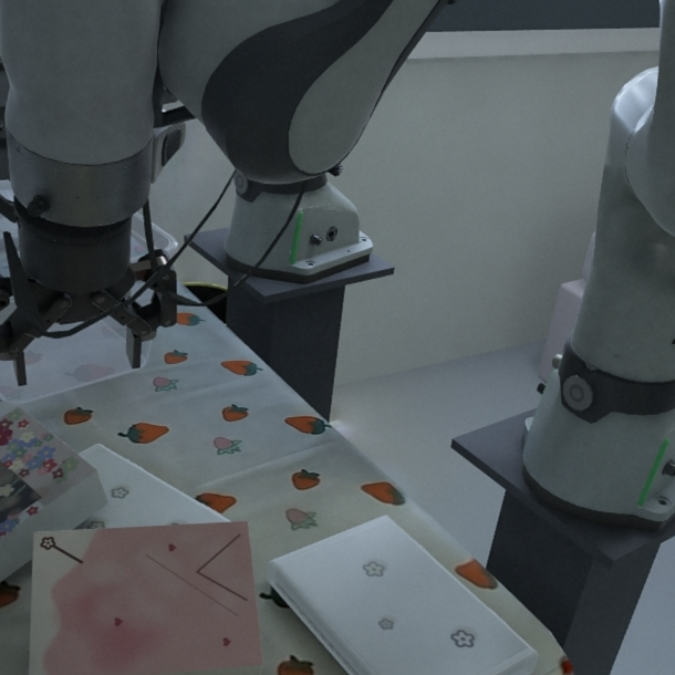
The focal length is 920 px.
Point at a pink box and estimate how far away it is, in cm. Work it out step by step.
Position in the image: (170, 585)
Endpoints: (31, 618), (257, 606)
Size in the image = √((257 - 31)² + (618 - 606)²) = 226 px
Physical size ≈ 16.5 cm
Depth = focal length × physical size / size in the image = 920 × 16.5 / 226 = 67.2 cm
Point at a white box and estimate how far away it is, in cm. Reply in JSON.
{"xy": [357, 573], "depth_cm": 79.2}
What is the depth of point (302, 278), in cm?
129.2
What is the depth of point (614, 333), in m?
0.823
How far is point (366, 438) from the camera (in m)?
2.260
